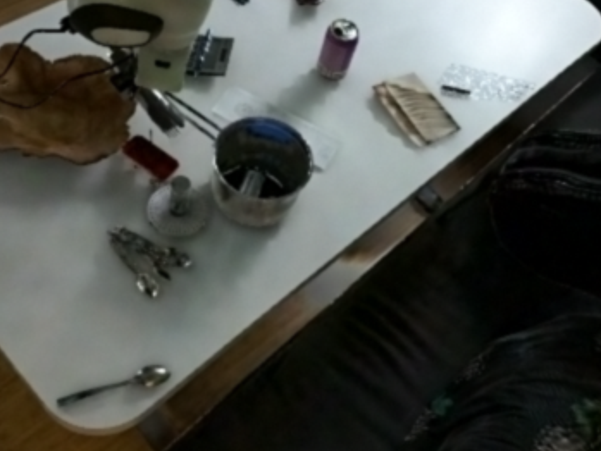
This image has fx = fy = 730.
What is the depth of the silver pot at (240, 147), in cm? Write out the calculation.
Real size ≈ 15.6 cm
Opposite edges: (219, 206), (241, 118)
Size in the image = sqrt((241 - 219)^2 + (206 - 118)^2) = 91 px
Distance from the camera = focal length * real size / size in the image = 730 * 15.6 / 91 = 125.1 cm
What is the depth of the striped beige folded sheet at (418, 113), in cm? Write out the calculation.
Real size ≈ 16.4 cm
Opposite edges: (391, 79), (439, 139)
Size in the image = sqrt((439 - 391)^2 + (139 - 79)^2) = 77 px
Distance from the camera = focal length * real size / size in the image = 730 * 16.4 / 77 = 155.5 cm
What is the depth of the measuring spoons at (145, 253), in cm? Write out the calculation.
Real size ≈ 12.2 cm
Opposite edges: (122, 228), (170, 280)
Size in the image = sqrt((170 - 122)^2 + (280 - 228)^2) = 71 px
Distance from the camera = focal length * real size / size in the image = 730 * 12.2 / 71 = 125.4 cm
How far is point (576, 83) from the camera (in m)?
2.28
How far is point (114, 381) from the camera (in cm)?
107.5
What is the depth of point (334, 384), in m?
1.36
